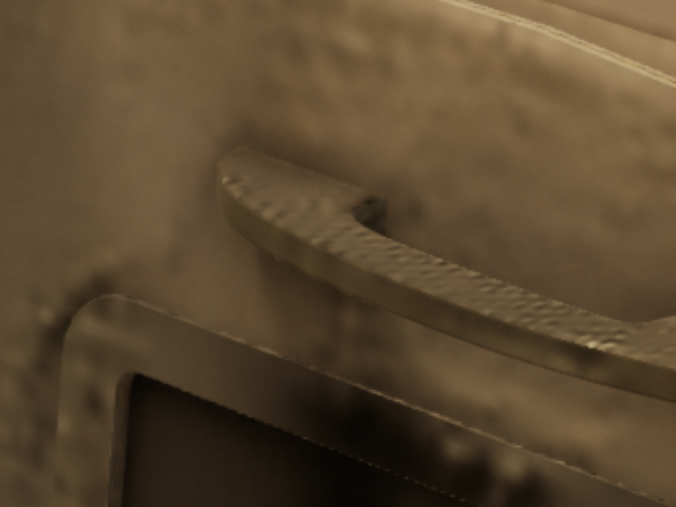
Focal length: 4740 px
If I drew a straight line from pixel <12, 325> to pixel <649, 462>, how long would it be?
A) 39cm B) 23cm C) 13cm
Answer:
C
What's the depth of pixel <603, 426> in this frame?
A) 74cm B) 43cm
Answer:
A
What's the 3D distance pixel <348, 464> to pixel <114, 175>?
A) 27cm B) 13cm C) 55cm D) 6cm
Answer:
D
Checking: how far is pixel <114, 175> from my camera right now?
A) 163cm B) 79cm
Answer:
B
